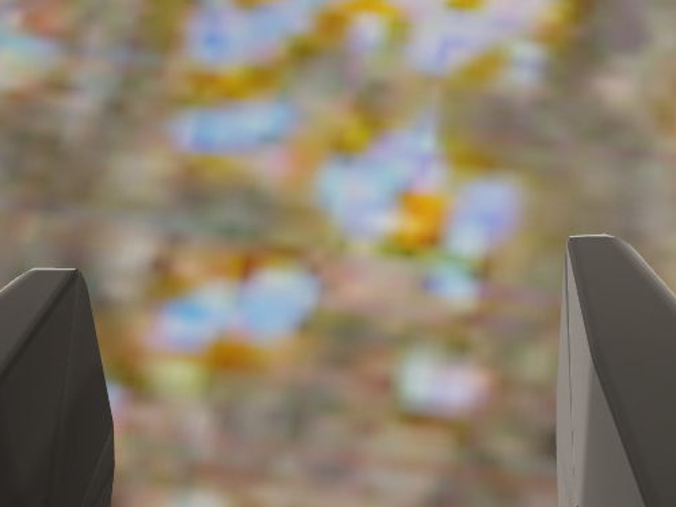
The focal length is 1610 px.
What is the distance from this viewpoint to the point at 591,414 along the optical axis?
67mm

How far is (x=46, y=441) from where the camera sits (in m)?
0.08

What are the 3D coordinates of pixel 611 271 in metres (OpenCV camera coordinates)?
(0.013, 0.001, 0.076)

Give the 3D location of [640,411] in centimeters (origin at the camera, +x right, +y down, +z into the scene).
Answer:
(1.1, 0.6, 6.0)

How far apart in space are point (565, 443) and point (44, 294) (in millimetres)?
28

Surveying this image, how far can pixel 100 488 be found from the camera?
91mm

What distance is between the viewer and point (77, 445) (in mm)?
86

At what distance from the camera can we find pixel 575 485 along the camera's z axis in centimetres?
7.6

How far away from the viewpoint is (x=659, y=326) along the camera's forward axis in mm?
68

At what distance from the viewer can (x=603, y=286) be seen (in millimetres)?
74

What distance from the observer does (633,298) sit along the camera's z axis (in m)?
0.07

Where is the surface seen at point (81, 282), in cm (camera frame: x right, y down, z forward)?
(-1.4, 0.2, 8.7)

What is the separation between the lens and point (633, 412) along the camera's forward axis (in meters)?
0.06
